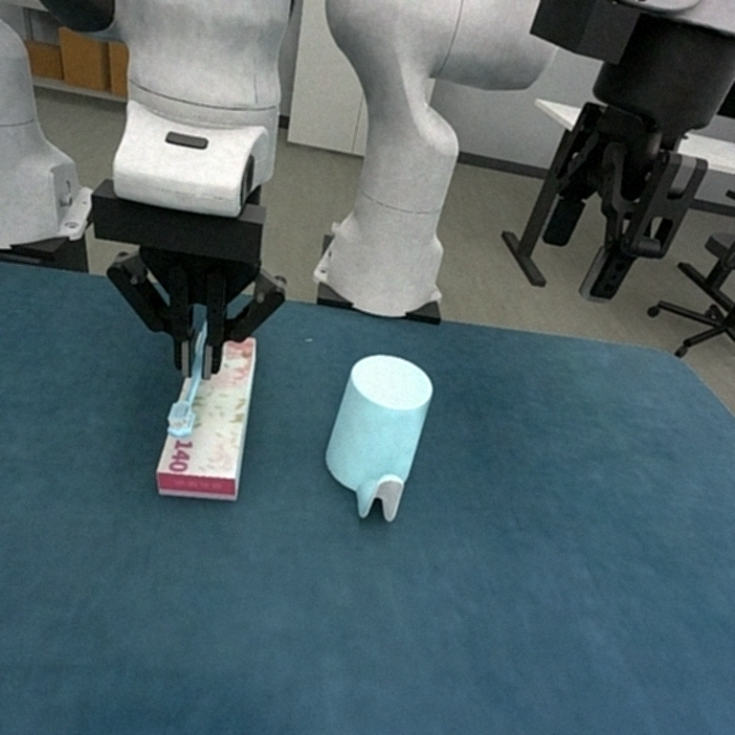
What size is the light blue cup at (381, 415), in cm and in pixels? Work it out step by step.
Real size ≈ 12.8 cm
Opposite edges: (357, 497), (399, 357)
Apparent size = √((399 − 357)² + (497 − 357)²) = 146 px
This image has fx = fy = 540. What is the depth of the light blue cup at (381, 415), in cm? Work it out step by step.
Distance from the camera = focal length × real size ÷ apparent size = 540 × 12.8 ÷ 146 = 47.3 cm
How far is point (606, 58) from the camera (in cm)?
29.0
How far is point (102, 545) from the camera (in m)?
0.40
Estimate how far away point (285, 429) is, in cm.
52.9
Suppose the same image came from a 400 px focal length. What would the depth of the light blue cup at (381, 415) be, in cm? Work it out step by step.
Distance from the camera = focal length × real size ÷ apparent size = 400 × 12.8 ÷ 146 = 35.1 cm
